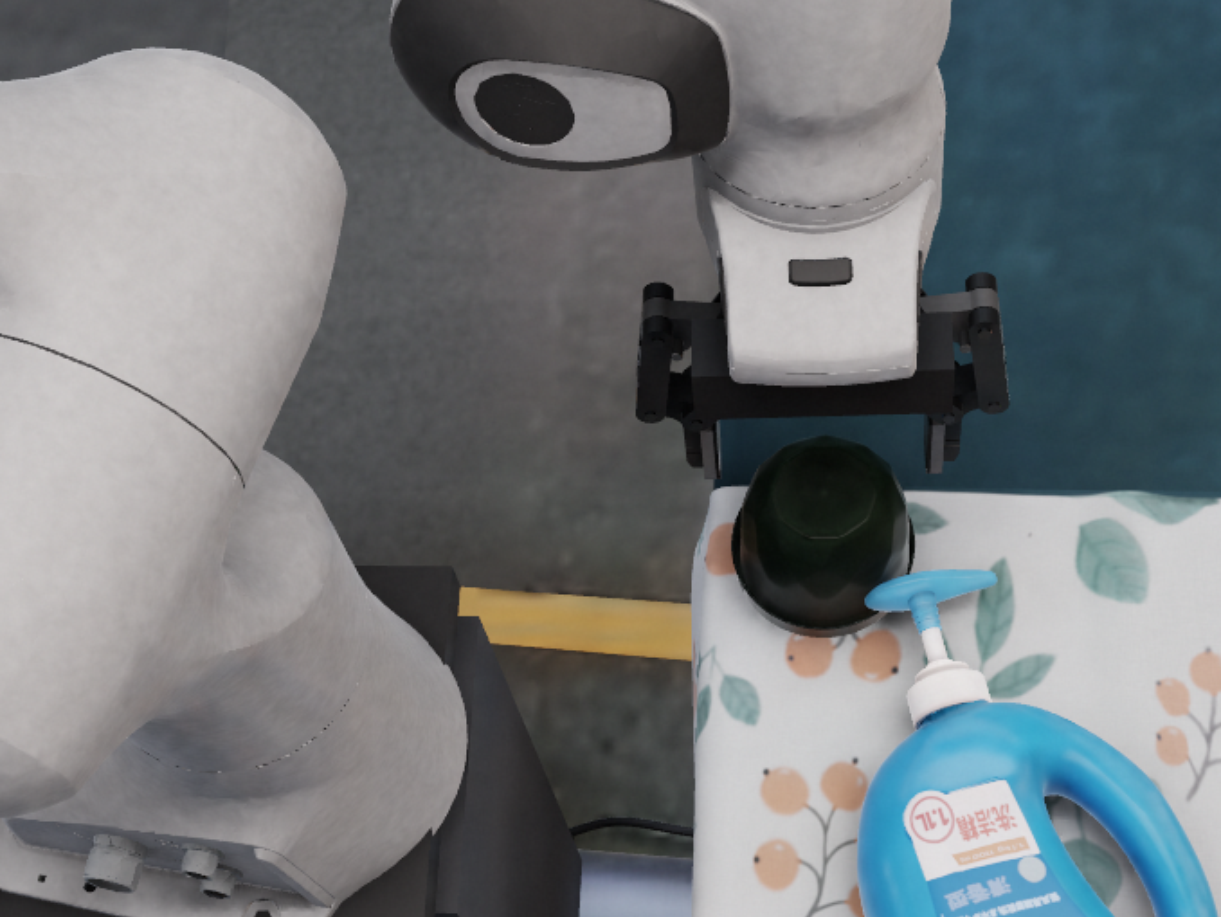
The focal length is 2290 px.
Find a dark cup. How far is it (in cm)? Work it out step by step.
Position in the image: (850, 523)
Edge pixels: (824, 434), (824, 626)
Size in pixels = 626 - 434 = 192 px
Real size: about 8.8 cm
Distance = focal length * real size / size in pixels = 2290 * 8.8 / 192 = 105.0 cm
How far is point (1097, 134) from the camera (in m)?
1.140
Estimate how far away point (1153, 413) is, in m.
1.079
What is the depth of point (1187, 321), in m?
1.097
